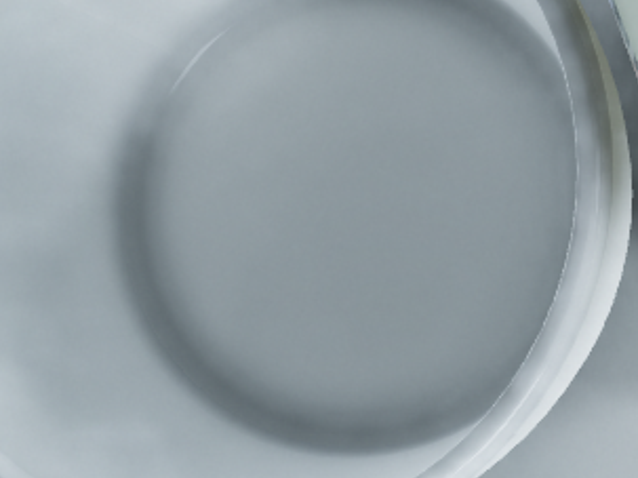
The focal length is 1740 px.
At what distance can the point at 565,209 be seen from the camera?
0.179 metres

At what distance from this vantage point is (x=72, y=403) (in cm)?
15.6

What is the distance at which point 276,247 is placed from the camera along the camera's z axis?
0.185 m

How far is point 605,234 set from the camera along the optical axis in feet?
0.405

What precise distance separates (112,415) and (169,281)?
0.097 ft

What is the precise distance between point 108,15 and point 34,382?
38mm

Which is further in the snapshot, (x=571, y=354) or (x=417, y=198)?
(x=417, y=198)

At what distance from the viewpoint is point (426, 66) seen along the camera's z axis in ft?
0.598

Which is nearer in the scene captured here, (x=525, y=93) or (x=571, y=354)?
(x=571, y=354)

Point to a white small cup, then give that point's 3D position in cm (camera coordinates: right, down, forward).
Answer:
(169, 89), at (-1.6, -1.6, 18.8)

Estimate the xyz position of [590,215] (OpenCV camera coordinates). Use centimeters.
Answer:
(1.9, -0.2, 12.3)

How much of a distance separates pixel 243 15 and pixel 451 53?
23 millimetres

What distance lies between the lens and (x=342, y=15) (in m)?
0.184

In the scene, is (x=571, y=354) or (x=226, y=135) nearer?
(x=571, y=354)

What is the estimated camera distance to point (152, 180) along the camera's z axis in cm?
18.8

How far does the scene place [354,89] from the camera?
18.4 centimetres

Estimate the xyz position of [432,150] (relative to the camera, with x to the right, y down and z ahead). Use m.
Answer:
(0.012, -0.009, 0.182)
